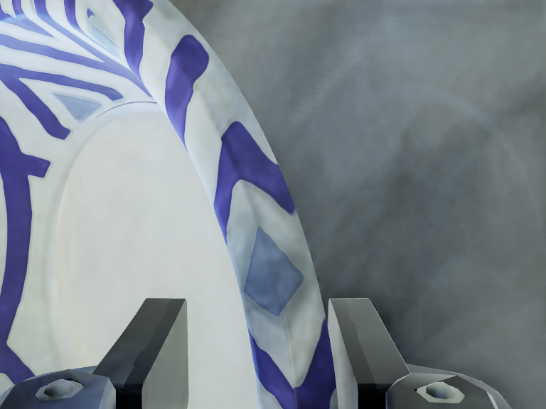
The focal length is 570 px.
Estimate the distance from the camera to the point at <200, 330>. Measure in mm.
140

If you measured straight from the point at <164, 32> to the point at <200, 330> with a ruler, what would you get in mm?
79

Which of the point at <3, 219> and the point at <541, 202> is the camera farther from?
point at <3, 219>

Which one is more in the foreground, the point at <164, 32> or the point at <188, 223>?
point at <164, 32>

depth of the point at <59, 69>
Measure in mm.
133

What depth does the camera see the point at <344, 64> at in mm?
123

